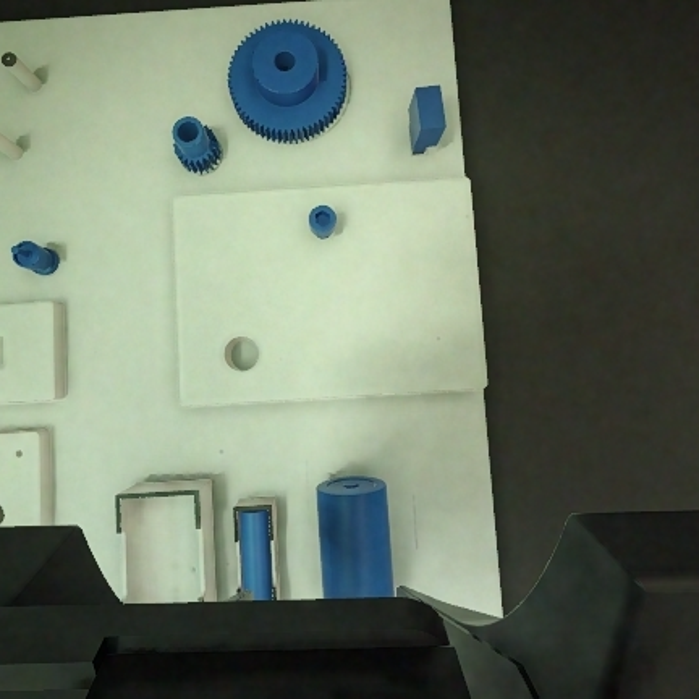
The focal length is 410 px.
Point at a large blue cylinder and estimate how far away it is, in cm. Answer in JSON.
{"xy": [350, 525], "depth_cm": 17.4}
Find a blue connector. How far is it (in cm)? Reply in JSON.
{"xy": [434, 125], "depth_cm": 19.2}
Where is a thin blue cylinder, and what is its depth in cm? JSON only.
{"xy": [256, 567], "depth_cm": 19.1}
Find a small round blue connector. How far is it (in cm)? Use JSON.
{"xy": [29, 249], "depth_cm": 20.4}
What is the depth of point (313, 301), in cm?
20.0
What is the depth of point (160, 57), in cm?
22.4
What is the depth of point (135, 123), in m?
0.221
